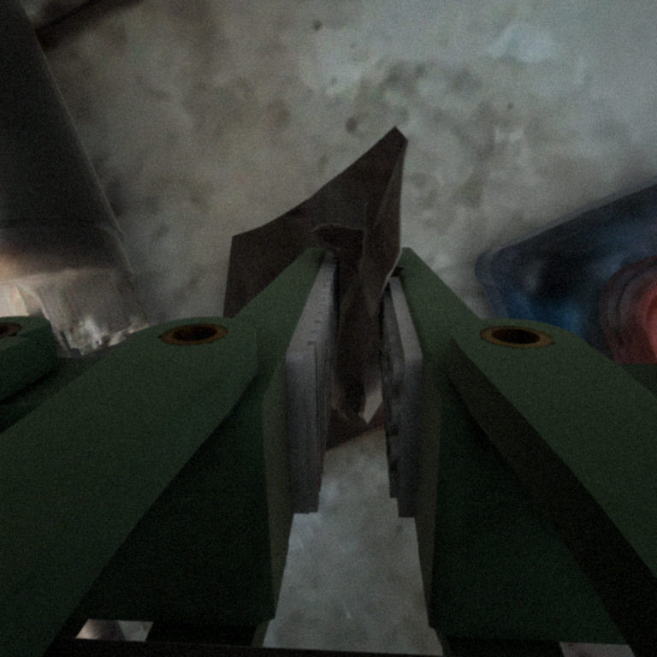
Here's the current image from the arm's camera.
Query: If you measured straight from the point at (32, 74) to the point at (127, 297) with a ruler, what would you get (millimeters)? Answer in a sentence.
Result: The point at (32, 74) and the point at (127, 297) sit about 69 millimeters from each other.
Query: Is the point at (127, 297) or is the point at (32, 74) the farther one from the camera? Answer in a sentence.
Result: Of the point at (127, 297) and the point at (32, 74), the more remote from the camera is the point at (127, 297).
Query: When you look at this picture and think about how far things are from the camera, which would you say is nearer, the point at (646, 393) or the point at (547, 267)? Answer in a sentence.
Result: Checking the point at (646, 393) against the point at (547, 267), the one with less depth is the point at (646, 393).
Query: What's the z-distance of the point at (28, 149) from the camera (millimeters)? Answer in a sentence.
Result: The z-distance from the camera to the point at (28, 149) is 126 millimeters.
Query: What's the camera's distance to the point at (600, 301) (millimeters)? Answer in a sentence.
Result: The picture puts the point at (600, 301) at a depth of 145 millimeters.
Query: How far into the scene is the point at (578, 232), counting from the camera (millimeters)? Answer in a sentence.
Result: The distance between the lens and the point at (578, 232) is 168 millimeters.
